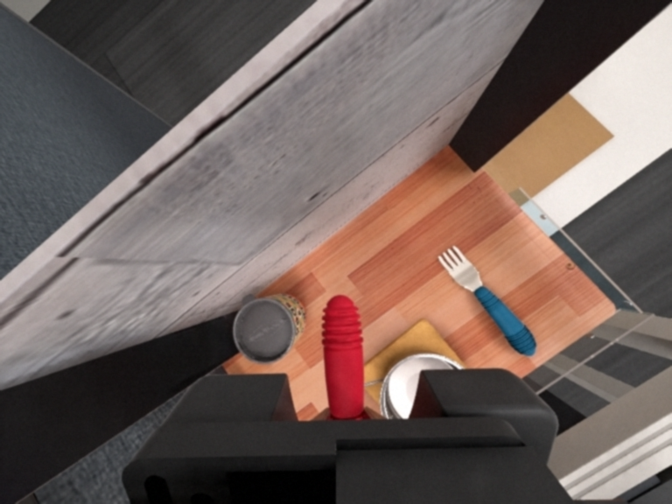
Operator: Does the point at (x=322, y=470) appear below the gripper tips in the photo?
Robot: Yes.
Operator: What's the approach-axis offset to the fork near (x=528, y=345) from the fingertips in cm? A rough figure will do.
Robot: 10 cm.
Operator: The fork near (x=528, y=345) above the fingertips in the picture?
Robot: Yes.
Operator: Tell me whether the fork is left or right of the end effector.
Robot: Right.
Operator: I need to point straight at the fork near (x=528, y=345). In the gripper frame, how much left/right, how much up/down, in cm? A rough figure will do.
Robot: Right by 20 cm, down by 3 cm.
